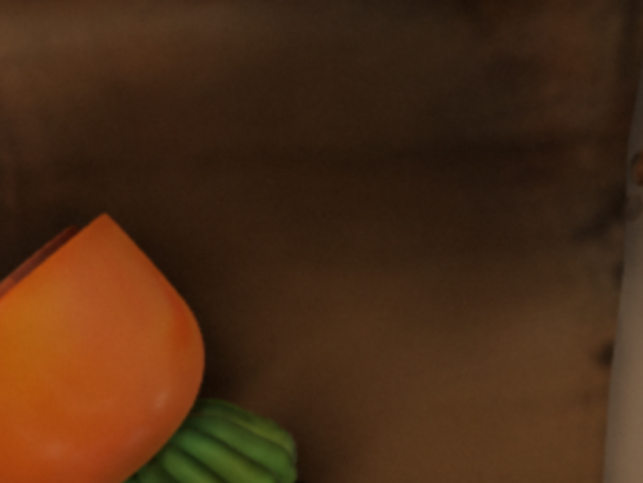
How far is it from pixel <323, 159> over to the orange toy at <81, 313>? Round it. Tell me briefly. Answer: ~5 centimetres
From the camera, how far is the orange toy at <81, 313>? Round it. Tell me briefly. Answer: Somewhere near 9 centimetres.
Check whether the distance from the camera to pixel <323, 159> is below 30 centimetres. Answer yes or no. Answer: Yes.
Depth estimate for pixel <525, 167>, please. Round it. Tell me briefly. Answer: 13 centimetres, roughly.
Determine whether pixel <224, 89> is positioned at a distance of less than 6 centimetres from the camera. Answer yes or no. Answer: No.
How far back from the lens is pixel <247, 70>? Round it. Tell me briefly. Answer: I'd say 12 centimetres.
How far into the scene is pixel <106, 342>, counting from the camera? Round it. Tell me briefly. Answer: Depth: 9 centimetres.
